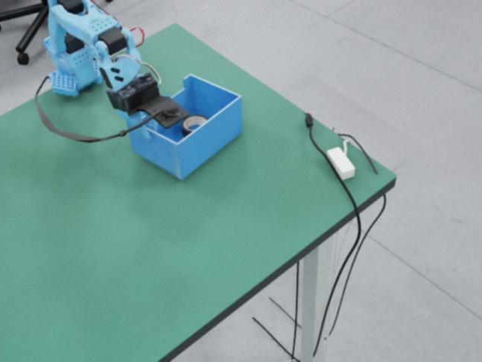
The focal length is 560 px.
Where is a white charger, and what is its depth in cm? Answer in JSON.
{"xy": [343, 163], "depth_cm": 89.8}
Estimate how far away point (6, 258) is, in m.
0.882
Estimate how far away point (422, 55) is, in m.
2.256
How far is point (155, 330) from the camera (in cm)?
76.5
